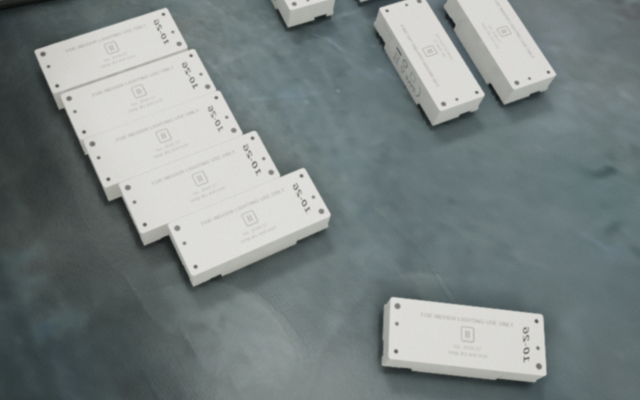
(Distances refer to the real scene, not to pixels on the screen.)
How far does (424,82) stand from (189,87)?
163 millimetres

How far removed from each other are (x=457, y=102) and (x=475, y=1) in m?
0.09

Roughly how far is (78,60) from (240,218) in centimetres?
15.7

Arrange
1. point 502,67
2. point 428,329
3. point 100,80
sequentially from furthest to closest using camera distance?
1. point 502,67
2. point 100,80
3. point 428,329

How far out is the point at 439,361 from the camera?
1.350 ft

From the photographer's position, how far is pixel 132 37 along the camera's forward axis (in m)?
0.48

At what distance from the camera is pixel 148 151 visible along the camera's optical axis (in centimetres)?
44.6

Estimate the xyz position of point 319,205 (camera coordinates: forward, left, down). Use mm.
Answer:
(445, 0, 3)

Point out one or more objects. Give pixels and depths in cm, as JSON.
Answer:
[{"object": "marked white component", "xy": [97, 47], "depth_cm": 47.4}]

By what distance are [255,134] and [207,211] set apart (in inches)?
2.49

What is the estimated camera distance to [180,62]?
478mm

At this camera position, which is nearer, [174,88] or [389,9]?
[174,88]

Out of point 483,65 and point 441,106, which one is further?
point 483,65

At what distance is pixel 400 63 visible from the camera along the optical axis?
0.52 m

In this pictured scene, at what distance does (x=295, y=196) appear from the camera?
0.45 meters

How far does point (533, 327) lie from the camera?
0.43 meters

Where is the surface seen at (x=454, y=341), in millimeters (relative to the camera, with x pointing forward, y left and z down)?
(418, -80, 84)

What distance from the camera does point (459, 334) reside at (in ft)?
1.38
